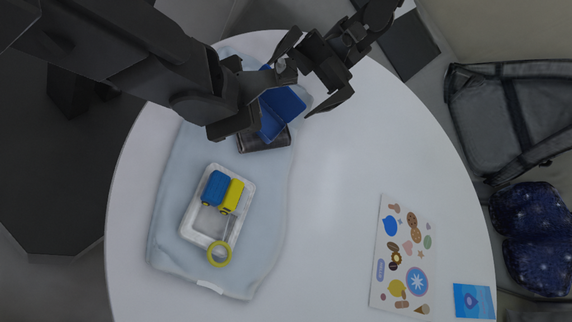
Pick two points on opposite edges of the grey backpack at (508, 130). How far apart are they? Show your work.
Actual span ~ 41.6 cm
Edge pixels: (506, 60), (511, 181)
Span in the image = sqrt((511 - 506)**2 + (181 - 60)**2) = 121 px
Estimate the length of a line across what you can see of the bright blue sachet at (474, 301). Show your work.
Actual span ~ 6.7 cm
Edge pixels: (473, 318), (475, 285)
Span in the image = sqrt((475 - 473)**2 + (318 - 285)**2) = 33 px
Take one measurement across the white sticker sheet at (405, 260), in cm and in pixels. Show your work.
Actual span ~ 19.8 cm
Edge pixels: (400, 314), (411, 210)
Span in the image = sqrt((411 - 400)**2 + (314 - 210)**2) = 105 px
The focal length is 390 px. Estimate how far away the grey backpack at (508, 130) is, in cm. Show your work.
Distance = focal length * actual span / span in the image = 390 * 41.6 / 121 = 134.1 cm
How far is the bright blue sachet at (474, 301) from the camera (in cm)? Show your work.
Distance = focal length * actual span / span in the image = 390 * 6.7 / 33 = 79.2 cm
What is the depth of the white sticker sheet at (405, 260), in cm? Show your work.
Distance = focal length * actual span / span in the image = 390 * 19.8 / 105 = 73.5 cm
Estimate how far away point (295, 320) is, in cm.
57.9
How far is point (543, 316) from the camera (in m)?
1.120
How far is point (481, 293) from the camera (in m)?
0.807
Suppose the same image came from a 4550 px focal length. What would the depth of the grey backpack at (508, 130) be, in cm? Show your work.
Distance = focal length * actual span / span in the image = 4550 * 41.6 / 121 = 1564.3 cm
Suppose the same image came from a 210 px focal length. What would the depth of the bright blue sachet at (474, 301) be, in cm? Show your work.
Distance = focal length * actual span / span in the image = 210 * 6.7 / 33 = 42.6 cm
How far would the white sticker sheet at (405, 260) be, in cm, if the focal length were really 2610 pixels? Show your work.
Distance = focal length * actual span / span in the image = 2610 * 19.8 / 105 = 492.2 cm
